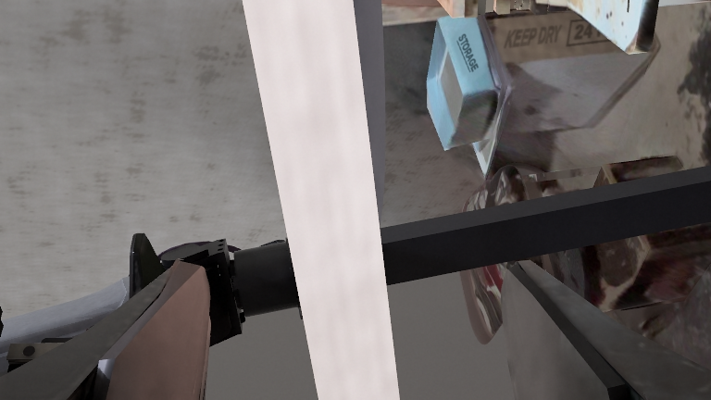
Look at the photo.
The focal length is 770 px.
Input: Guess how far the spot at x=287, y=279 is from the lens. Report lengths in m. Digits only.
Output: 0.692
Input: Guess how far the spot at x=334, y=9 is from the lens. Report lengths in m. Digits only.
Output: 0.105
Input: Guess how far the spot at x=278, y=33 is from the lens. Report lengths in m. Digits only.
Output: 0.105
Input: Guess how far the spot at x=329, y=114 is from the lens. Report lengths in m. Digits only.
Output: 0.112
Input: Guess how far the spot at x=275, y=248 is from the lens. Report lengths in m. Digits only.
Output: 0.707
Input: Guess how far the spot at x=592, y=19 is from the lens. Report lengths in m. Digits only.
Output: 0.862
